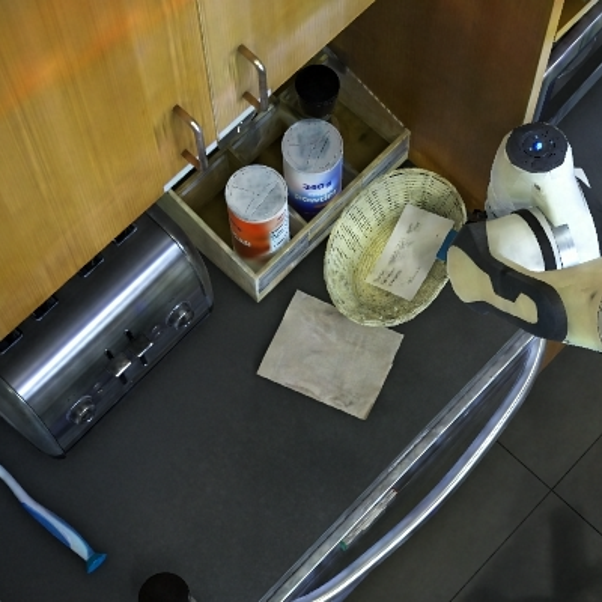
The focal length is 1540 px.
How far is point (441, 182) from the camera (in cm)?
208.1
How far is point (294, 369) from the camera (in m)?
2.02
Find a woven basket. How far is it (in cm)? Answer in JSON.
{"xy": [361, 301], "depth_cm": 206.4}
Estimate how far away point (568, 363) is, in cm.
296.9
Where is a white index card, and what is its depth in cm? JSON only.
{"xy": [392, 276], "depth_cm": 206.6}
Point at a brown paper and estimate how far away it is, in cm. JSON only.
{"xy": [321, 372], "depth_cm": 202.2}
